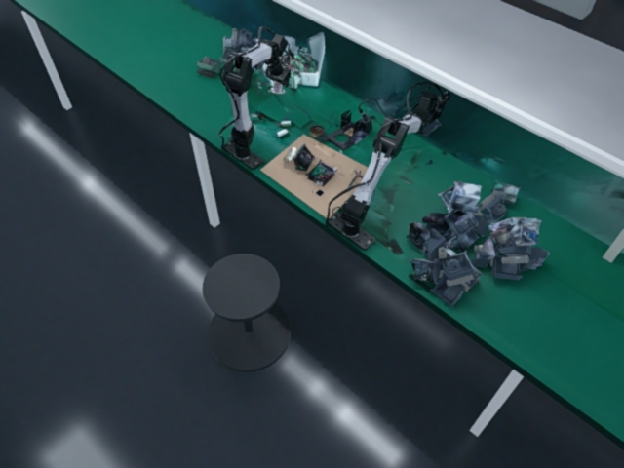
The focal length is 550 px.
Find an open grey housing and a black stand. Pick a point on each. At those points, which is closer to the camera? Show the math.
Open grey housing: at (422, 268), depth: about 193.4 cm
Black stand: at (362, 130), depth: about 241.2 cm
Compare the depths: 193.4 < 241.2
Answer: open grey housing
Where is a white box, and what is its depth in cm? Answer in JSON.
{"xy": [302, 79], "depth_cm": 267.8}
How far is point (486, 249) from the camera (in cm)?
197.6
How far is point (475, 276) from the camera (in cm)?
190.6
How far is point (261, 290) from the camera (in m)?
2.313
